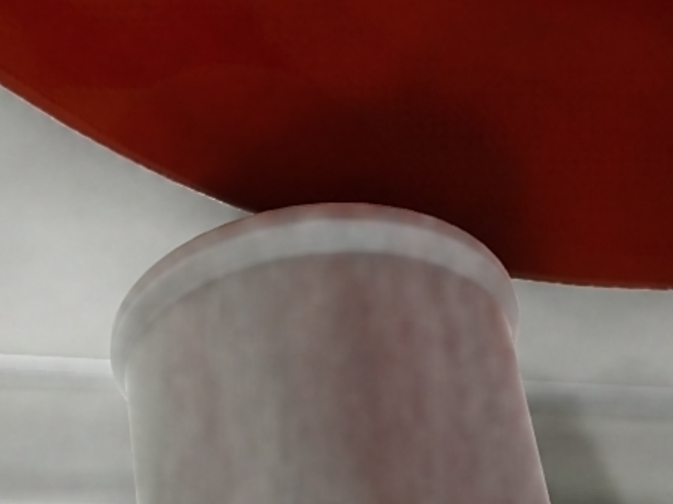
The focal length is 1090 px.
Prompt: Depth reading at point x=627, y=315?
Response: About 0.196 metres.

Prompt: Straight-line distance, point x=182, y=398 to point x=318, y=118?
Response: About 0.040 metres.

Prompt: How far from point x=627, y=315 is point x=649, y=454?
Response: About 0.031 metres.

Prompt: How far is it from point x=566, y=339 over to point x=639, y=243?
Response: About 0.057 metres.

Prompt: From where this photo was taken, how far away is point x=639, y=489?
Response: About 0.207 metres.

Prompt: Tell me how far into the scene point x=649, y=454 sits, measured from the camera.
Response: About 0.211 metres.

